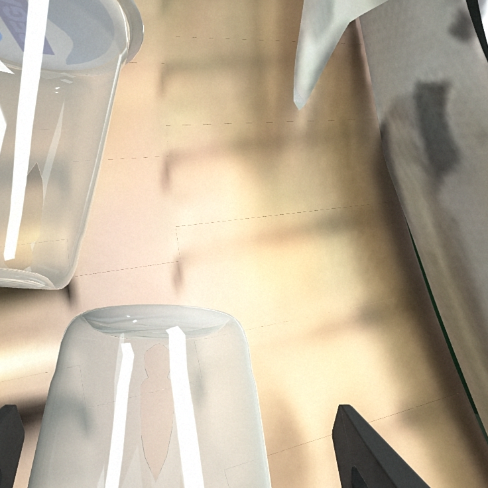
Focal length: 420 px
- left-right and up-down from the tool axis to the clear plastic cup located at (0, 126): Left 40 millimetres, then up 79 millimetres.
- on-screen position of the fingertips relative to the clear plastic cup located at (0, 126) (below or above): Below.
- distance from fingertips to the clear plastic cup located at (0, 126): 90 millimetres.
